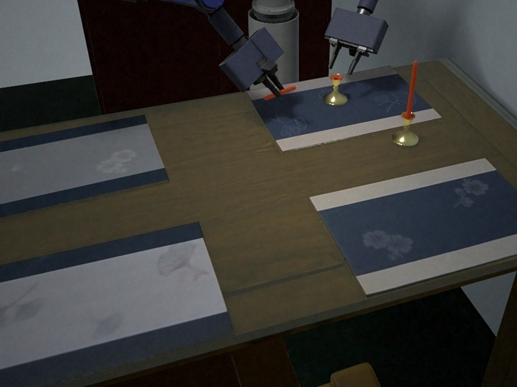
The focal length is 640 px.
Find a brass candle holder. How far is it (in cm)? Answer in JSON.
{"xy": [335, 97], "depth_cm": 173.2}
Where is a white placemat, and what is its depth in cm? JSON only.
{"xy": [93, 288], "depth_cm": 119.5}
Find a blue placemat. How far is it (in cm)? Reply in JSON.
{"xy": [430, 225], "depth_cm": 134.7}
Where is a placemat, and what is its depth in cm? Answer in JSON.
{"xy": [77, 175], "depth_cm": 146.8}
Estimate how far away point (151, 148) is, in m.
1.56
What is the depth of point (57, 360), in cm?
106.8
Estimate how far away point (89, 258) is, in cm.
125.7
